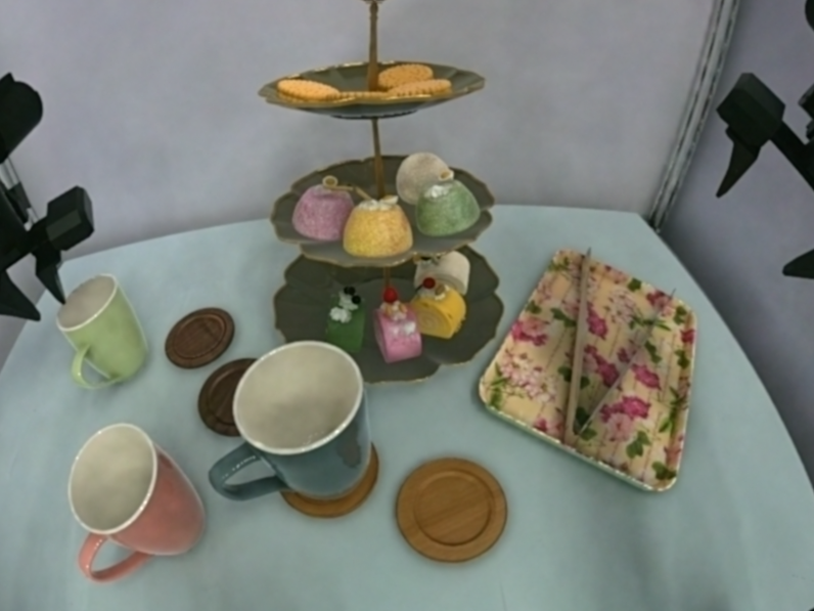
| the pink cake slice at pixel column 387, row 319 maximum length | 6.9 cm |
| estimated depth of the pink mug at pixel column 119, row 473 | 25.2 cm |
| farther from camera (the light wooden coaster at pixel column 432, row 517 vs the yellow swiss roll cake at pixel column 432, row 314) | the yellow swiss roll cake |
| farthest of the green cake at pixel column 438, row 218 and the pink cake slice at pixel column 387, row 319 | the pink cake slice |
